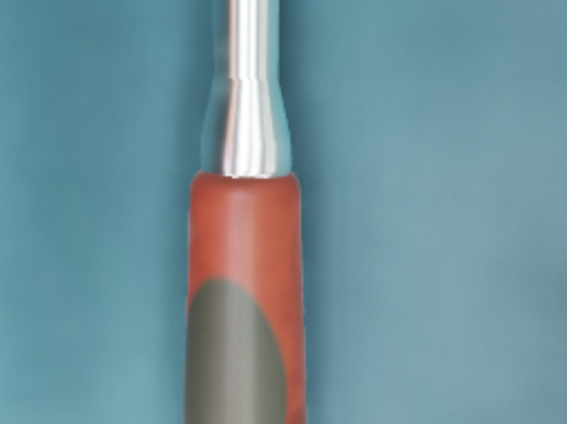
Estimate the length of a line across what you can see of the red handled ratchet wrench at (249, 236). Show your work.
Physical size ≈ 1.9 cm
Endpoints: (188, 236), (301, 236)
Size in pixels = 301 − 188 = 113 px
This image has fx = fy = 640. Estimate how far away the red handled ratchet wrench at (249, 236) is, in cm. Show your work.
Distance from the camera = focal length × physical size / size in pixels = 640 × 1.9 / 113 = 10.8 cm
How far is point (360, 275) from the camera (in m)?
0.128
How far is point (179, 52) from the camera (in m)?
0.122
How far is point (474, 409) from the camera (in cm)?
13.2
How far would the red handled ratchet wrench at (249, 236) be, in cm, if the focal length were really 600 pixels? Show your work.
Distance from the camera = focal length × physical size / size in pixels = 600 × 1.9 / 113 = 10.1 cm
